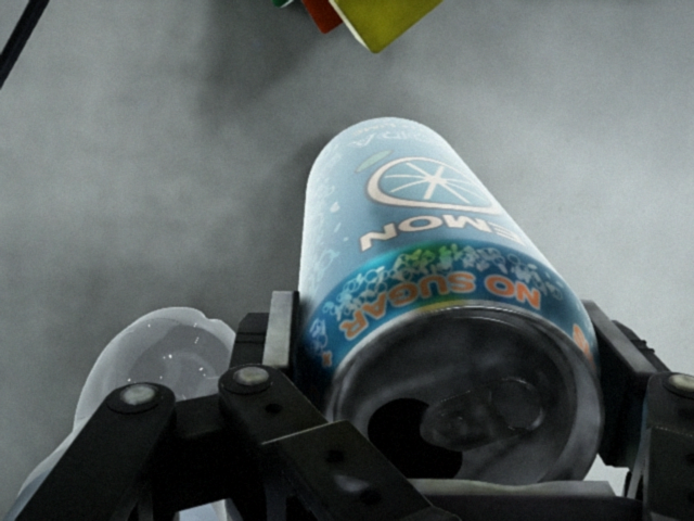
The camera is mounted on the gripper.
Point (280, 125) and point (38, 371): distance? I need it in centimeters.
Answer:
17.5
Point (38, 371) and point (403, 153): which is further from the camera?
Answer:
point (38, 371)
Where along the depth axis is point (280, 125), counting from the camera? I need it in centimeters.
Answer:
29.9
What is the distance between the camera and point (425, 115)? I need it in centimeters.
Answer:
30.1
